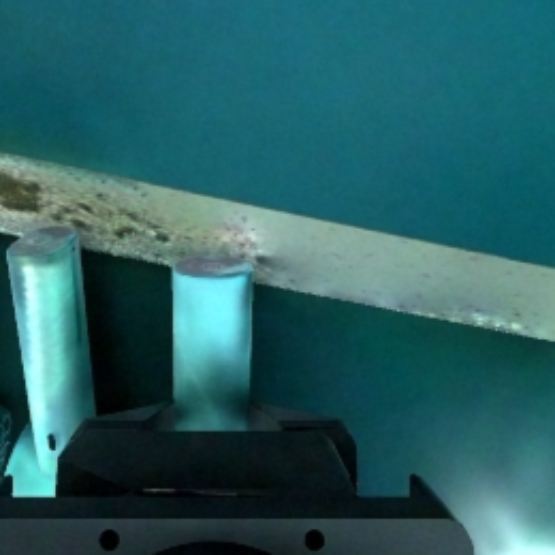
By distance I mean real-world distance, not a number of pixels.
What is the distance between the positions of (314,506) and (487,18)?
163 mm

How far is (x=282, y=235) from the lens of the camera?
0.172m

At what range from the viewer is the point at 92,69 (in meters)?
0.122

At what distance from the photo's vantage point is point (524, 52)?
147 mm

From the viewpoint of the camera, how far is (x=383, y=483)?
0.892ft

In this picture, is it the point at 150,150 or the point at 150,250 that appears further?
the point at 150,250

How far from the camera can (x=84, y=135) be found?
0.135 m

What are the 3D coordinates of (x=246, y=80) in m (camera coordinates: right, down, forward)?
(-0.013, -0.078, 0.134)

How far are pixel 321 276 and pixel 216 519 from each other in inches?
4.46

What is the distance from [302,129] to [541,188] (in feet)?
0.348

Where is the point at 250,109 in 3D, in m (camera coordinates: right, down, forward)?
(-0.012, -0.068, 0.141)

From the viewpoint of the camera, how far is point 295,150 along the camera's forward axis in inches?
6.04

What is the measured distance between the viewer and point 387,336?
0.213 metres

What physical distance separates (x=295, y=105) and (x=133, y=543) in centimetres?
13.6

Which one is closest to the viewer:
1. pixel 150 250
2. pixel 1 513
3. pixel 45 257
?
pixel 1 513

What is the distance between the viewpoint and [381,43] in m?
0.136
